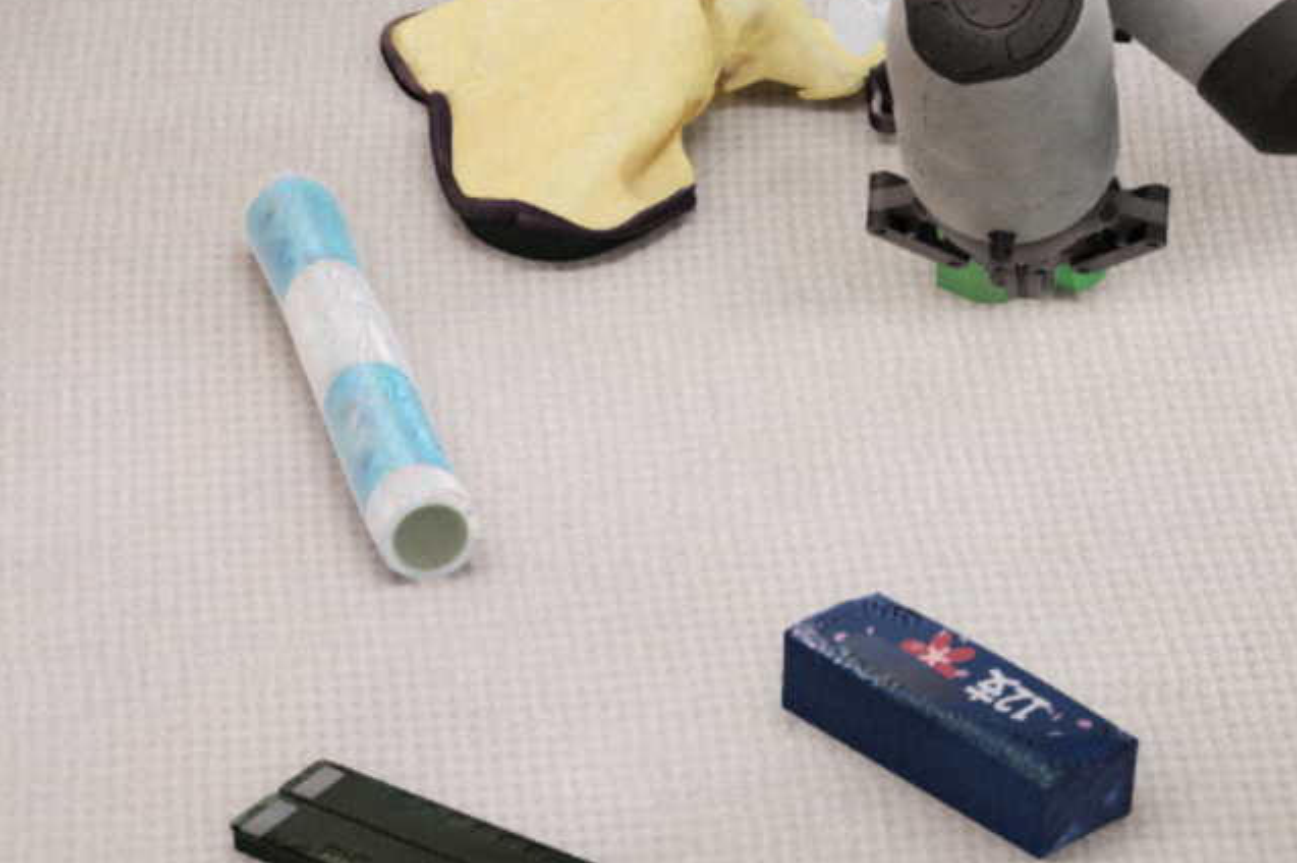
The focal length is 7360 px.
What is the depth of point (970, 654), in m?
3.162
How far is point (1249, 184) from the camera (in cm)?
359.9
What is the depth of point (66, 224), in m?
3.536
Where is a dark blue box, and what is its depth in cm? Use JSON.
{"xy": [953, 743], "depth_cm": 311.7}
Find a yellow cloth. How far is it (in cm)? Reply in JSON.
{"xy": [501, 60], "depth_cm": 364.1}
